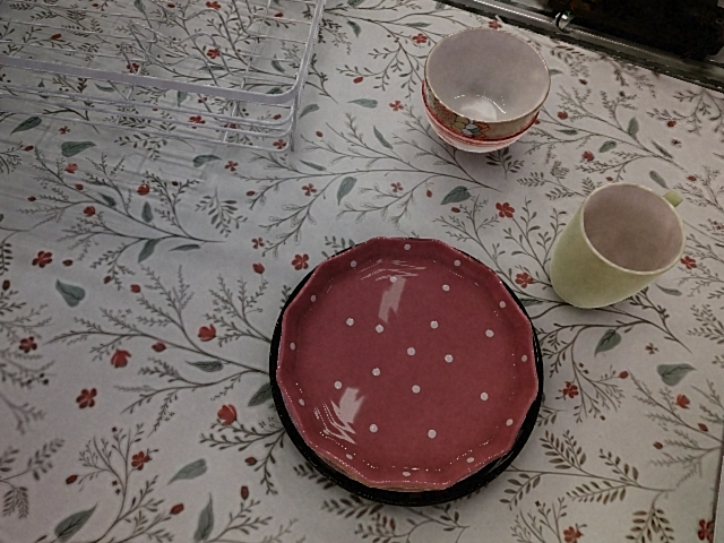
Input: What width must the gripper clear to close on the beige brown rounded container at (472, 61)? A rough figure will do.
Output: 12 centimetres.
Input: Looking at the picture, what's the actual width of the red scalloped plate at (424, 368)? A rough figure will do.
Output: 19 centimetres.
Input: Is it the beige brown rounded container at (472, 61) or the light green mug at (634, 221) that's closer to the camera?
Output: The light green mug.
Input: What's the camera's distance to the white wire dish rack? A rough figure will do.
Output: 45 centimetres.
